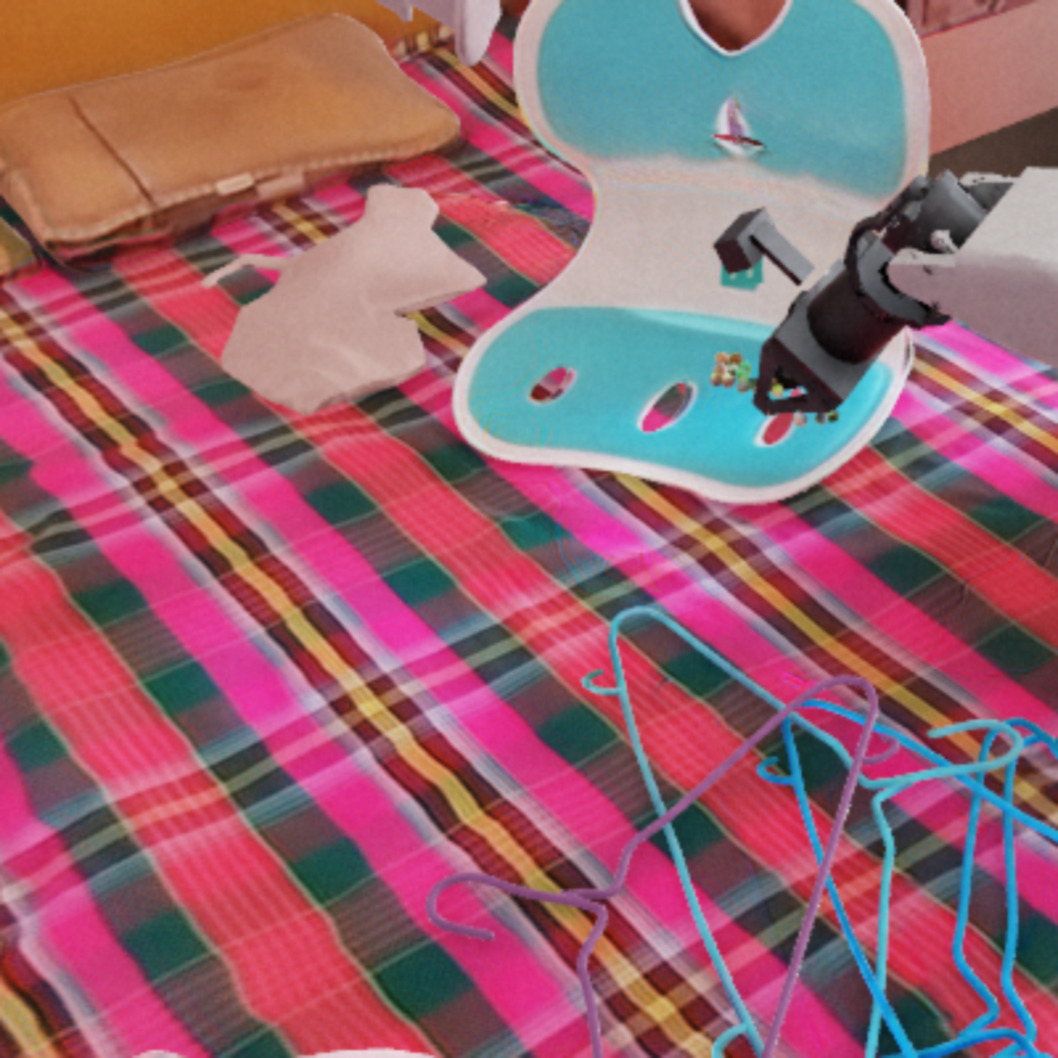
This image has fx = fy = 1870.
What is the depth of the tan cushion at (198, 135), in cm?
190.6
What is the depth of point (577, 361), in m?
1.553
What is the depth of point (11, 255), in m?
1.675
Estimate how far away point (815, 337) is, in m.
1.274
